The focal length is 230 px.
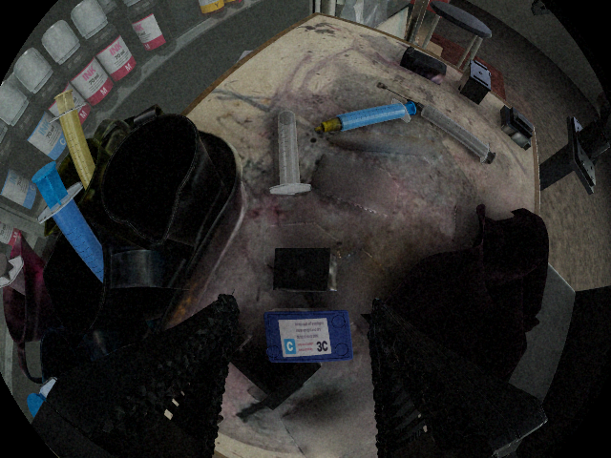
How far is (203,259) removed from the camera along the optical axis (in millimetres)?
126

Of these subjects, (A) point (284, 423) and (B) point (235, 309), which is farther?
(A) point (284, 423)

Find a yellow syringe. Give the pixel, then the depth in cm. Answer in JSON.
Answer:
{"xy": [74, 145], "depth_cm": 9.2}

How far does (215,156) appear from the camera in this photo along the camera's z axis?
0.152 metres

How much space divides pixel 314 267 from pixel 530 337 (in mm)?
600

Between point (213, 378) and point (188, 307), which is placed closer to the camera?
point (213, 378)

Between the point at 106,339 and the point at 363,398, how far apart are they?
0.162 meters

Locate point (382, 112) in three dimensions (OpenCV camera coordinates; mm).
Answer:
(68, -104, 181)

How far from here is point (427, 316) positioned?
144 mm

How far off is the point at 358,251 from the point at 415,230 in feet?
0.163

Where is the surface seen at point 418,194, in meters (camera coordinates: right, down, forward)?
(0.093, -0.029, 0.174)

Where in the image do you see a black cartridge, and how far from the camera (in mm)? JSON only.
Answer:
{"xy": [320, 263], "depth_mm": 131}

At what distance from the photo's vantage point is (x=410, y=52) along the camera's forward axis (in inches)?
8.00

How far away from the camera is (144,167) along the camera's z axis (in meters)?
0.122

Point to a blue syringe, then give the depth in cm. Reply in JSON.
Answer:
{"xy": [50, 188], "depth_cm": 5.8}

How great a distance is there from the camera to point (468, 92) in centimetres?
19.1

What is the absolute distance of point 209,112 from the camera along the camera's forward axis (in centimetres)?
20.2

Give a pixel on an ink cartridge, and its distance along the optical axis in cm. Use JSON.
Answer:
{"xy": [317, 324], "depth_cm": 11.0}

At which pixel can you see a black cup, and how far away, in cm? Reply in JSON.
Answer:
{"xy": [174, 161], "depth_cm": 13.8}

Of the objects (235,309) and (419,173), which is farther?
(419,173)

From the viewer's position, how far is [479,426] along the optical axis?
22mm

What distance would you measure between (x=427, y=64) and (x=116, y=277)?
1.113 feet
